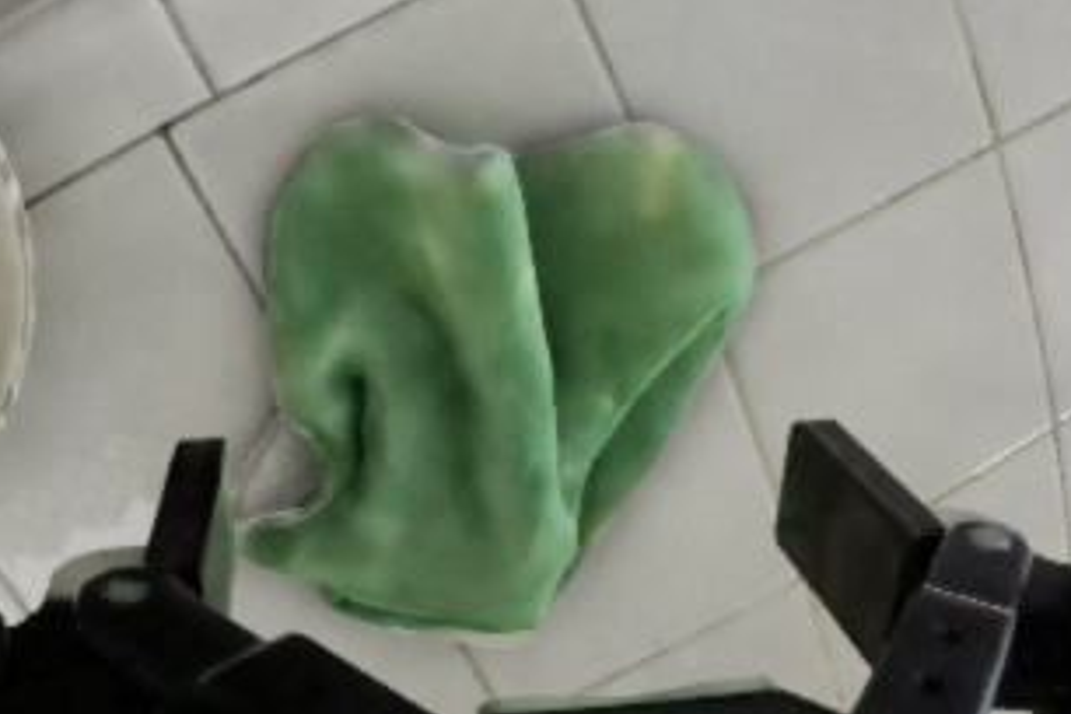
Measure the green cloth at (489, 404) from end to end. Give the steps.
Physical size ≈ 13.3 cm
Edges: (460, 640), (522, 150)
Size in pixels = √((522 - 460)² + (640 - 150)²) = 494 px
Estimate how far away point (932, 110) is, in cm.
29.8
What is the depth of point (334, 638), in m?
0.339
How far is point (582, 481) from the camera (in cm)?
31.4
